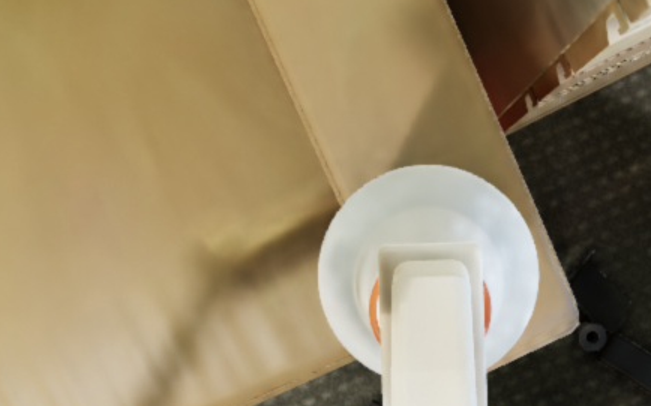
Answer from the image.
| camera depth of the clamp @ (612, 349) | 106.7 cm |
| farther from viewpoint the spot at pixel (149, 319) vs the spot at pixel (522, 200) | The spot at pixel (149, 319) |
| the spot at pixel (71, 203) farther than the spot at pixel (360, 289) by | 45.7 cm |
